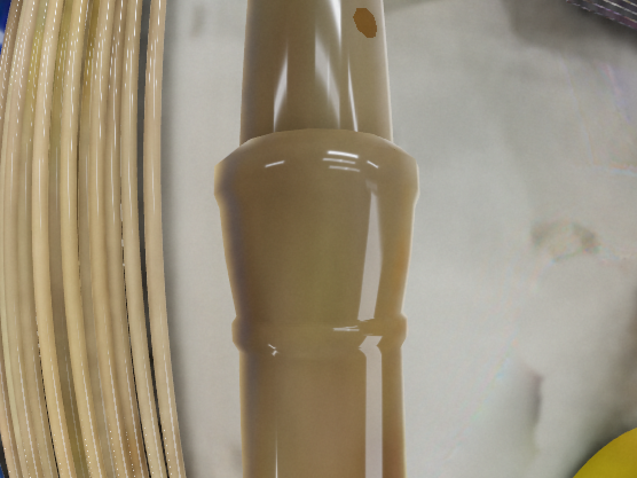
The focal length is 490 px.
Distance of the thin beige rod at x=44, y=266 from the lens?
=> around 14.6 cm
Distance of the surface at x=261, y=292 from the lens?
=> around 6.1 cm
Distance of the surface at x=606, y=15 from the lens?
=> around 17.2 cm
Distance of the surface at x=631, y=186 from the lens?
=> around 17.0 cm
